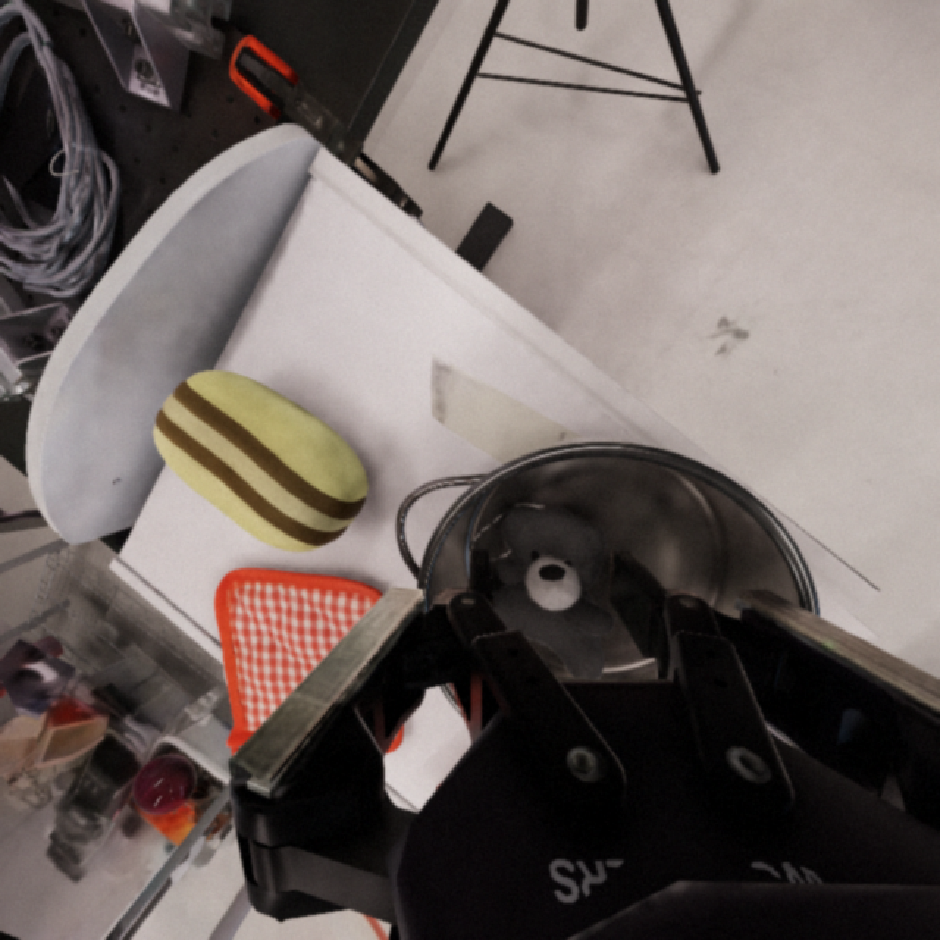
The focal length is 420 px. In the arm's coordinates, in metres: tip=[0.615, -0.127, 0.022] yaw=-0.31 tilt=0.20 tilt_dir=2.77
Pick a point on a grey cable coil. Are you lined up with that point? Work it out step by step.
Grey cable coil: pixel (59, 168)
Spot straight below the gripper: (548, 548)
Error right in the picture ≈ -0.367 m
Error up in the picture ≈ 0.223 m
Picture right, in the arm's axes = (cos(yaw), sin(yaw)) = (cos(-0.31), sin(-0.31)) = (0.952, -0.305)
Picture up, in the arm's axes = (-sin(yaw), cos(yaw)) = (0.305, 0.952)
Move = error right * picture right + error up * picture up = -0.367 * (0.952, -0.305) + 0.223 * (0.305, 0.952) = (-0.281, 0.324) m
Goal = tip + move = (0.615, -0.127) + (-0.281, 0.324) = (0.334, 0.197) m
Length of the move = sqrt((-0.281)^2 + 0.324^2) = 0.429 m
Lined up (within 0.02 m)? 0.429 >= 0.02, so no
